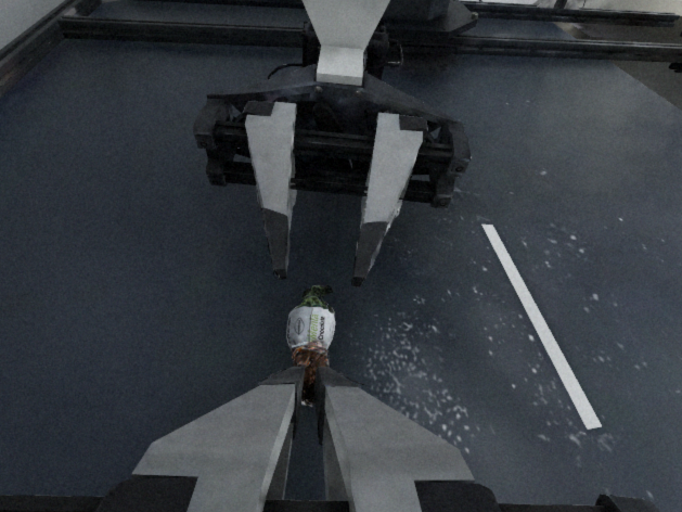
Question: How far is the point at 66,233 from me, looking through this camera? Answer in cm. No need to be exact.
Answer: Approx. 25 cm

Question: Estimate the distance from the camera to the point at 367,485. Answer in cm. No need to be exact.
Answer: Approx. 7 cm

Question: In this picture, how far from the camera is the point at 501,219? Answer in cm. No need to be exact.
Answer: Approx. 29 cm

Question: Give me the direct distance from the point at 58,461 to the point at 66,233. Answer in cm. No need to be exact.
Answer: Approx. 15 cm

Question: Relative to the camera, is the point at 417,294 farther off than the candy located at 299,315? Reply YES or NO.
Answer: YES

